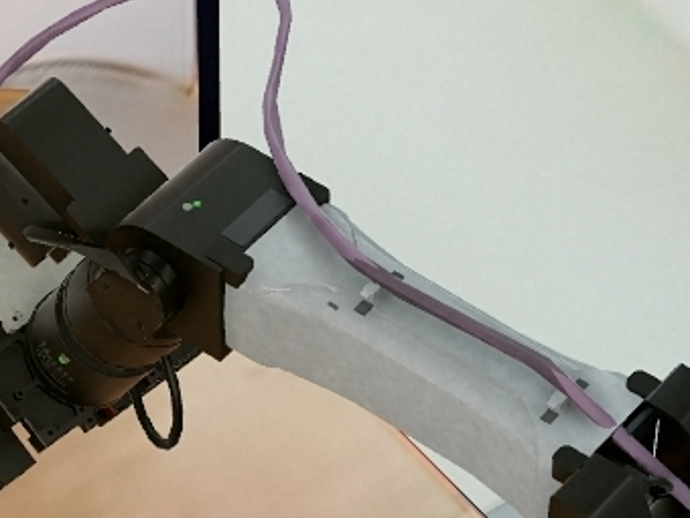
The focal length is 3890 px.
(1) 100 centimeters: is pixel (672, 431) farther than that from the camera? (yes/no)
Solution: Yes
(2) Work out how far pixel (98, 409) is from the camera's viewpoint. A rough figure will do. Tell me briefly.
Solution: The camera is 181 centimeters from pixel (98, 409).
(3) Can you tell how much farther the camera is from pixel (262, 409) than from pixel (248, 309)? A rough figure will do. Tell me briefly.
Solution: My estimate is 56 centimeters.
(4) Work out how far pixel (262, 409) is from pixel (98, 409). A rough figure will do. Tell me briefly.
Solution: Around 39 centimeters, point to point.
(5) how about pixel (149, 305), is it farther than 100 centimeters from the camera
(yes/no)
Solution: Yes
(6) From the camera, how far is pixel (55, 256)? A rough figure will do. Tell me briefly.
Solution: Close to 173 centimeters.
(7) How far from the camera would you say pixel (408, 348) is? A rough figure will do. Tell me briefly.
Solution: Pixel (408, 348) sits about 160 centimeters away.
